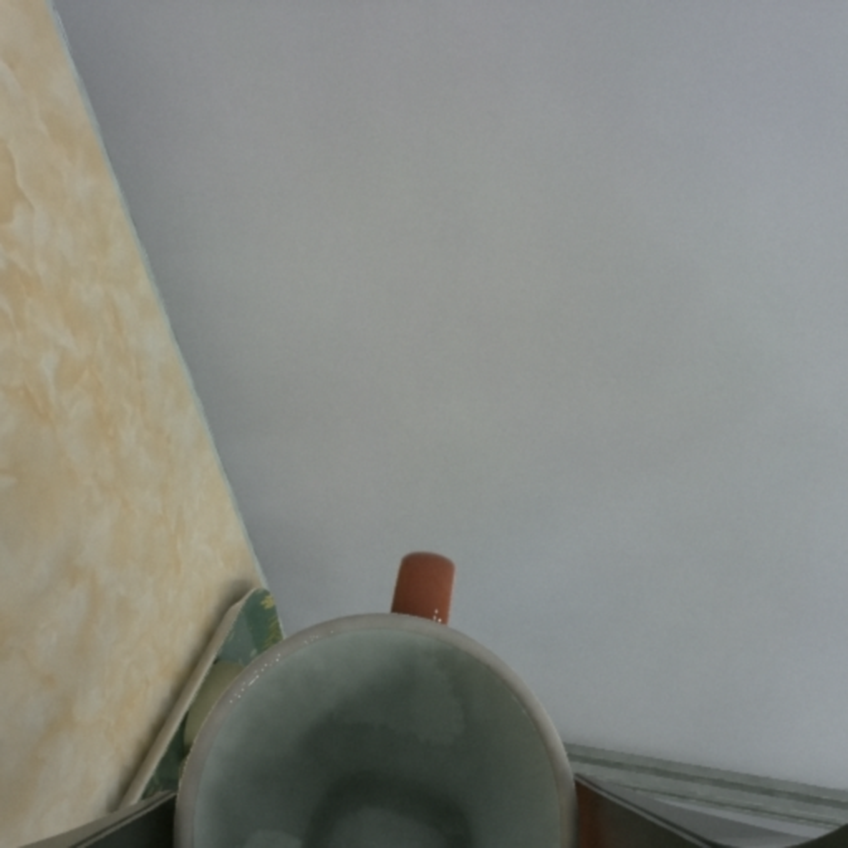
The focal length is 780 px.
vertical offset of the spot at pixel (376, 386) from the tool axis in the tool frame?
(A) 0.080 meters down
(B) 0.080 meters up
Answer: A
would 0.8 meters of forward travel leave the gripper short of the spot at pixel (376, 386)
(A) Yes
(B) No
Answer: B
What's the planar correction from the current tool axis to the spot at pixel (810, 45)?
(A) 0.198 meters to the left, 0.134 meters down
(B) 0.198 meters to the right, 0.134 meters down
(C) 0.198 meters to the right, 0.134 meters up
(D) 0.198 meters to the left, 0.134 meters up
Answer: C
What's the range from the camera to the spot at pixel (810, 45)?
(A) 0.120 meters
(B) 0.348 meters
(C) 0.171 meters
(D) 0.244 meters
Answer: B
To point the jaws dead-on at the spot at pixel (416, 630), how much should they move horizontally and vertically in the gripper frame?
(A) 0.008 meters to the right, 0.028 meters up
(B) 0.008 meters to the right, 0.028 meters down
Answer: A
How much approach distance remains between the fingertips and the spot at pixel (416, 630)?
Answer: 0.015 meters
